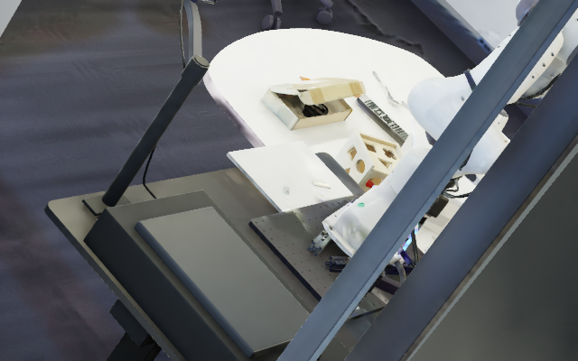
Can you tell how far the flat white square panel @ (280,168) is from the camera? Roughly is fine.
428 centimeters
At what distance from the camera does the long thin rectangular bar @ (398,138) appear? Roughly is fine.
508 centimeters
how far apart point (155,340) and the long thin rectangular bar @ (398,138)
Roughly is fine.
169 centimeters
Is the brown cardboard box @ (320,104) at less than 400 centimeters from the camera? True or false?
False
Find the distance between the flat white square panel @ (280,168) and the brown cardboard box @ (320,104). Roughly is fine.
71 centimeters
